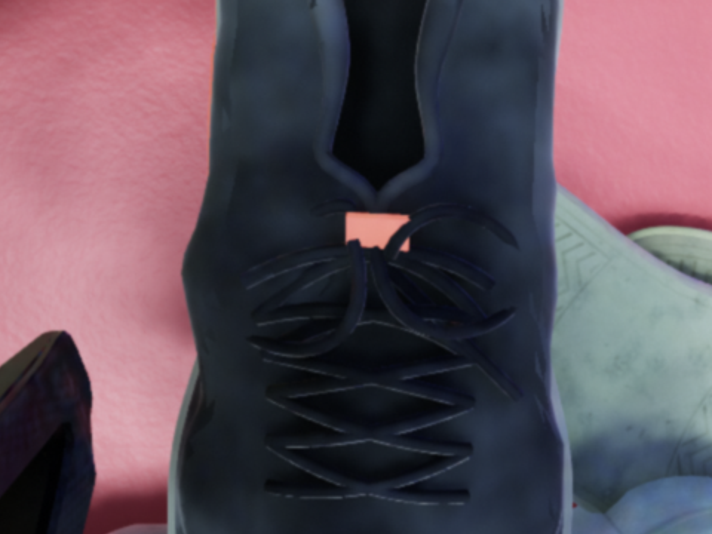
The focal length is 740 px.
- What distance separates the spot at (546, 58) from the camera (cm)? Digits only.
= 16.5
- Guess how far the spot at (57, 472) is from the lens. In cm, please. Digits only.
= 10.0
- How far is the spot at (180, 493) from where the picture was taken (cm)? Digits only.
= 19.3
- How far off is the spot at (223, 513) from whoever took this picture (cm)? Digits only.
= 18.3
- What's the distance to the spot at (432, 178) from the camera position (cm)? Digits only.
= 15.2
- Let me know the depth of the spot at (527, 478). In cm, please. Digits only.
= 17.8
